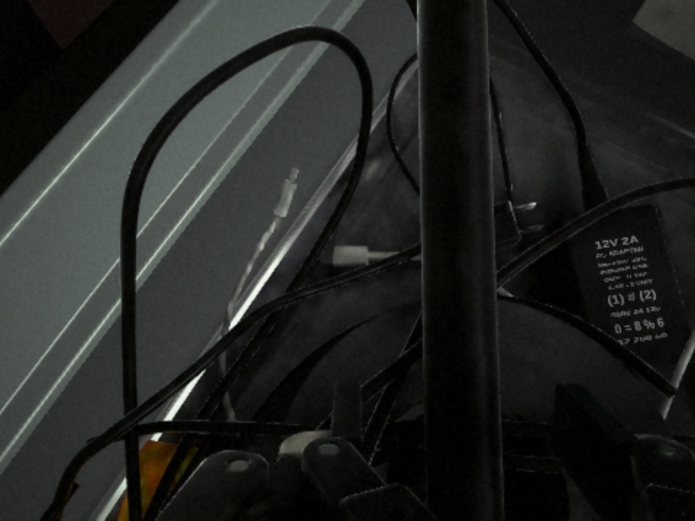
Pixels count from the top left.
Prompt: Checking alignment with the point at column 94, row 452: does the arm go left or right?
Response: left

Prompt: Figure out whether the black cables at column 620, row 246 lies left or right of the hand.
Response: right

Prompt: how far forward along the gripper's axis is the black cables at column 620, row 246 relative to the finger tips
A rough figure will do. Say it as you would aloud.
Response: twelve centimetres

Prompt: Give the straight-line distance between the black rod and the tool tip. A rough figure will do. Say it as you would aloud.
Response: six centimetres

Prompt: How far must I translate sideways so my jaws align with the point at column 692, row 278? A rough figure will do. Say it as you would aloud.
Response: right: sixteen centimetres

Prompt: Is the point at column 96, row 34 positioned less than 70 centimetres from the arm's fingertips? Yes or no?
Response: yes

